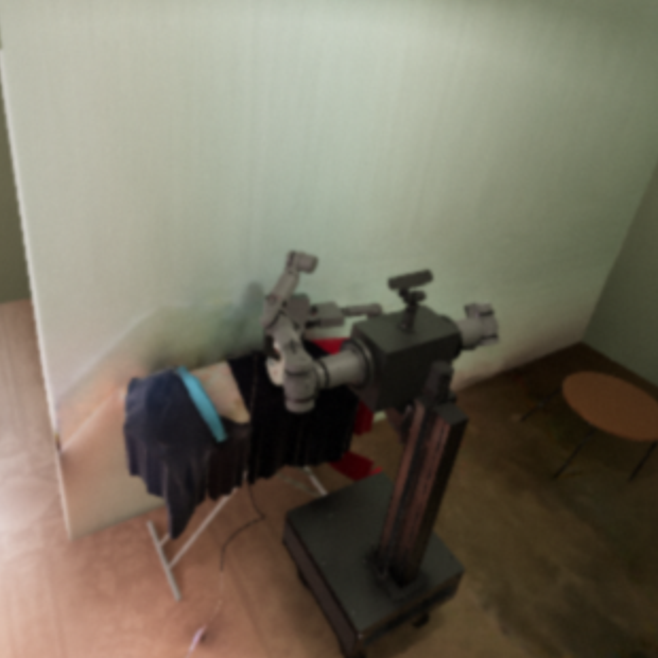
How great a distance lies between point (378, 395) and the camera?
1.71 metres

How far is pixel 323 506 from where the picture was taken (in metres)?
2.34

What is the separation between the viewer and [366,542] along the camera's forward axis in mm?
2231

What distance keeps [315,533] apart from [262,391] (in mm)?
604

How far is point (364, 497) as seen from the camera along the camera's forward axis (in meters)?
2.41

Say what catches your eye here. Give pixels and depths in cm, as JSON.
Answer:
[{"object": "dark blue garment", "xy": [166, 472], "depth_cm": 185.5}, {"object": "round wooden furniture", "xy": [618, 414], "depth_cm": 303.1}, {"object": "black garment", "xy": [228, 451], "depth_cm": 197.0}]

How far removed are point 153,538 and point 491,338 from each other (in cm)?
176.4

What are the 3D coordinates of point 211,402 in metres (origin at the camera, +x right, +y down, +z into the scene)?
(-0.445, 0.271, 1.990)

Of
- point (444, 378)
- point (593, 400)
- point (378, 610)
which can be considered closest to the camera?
point (444, 378)

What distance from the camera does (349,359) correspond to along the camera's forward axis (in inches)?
65.13

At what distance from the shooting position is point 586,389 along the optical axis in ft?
10.45

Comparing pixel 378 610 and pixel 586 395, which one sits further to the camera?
pixel 586 395

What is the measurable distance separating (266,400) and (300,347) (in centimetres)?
52.7

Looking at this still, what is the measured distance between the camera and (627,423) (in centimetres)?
298.2

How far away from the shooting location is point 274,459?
221.5cm

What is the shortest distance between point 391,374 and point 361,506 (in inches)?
35.89

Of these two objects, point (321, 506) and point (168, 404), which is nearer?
point (168, 404)

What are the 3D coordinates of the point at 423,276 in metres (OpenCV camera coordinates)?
(0.300, -0.170, 1.695)
